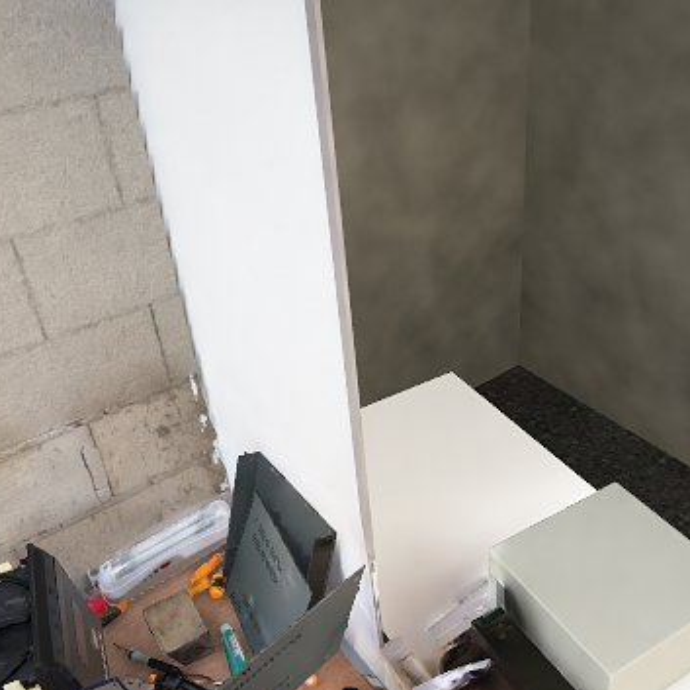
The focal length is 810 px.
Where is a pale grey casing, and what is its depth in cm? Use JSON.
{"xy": [651, 630], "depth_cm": 131.2}
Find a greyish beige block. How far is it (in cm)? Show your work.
Position in the image: (190, 642)
Endpoints: (164, 600), (195, 662)
Size in the image = sqrt((195 - 164)^2 + (662 - 600)^2) = 69 px
Actual size ≈ 13.3 cm
Depth = focal length * actual size / size in the image = 810 * 13.3 / 69 = 156.1 cm
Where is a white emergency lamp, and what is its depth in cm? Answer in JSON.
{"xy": [198, 542], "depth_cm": 172.5}
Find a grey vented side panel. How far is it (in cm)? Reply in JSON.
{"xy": [286, 671], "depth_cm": 114.7}
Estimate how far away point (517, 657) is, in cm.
139.0
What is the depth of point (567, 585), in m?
1.396
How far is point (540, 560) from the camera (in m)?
1.446
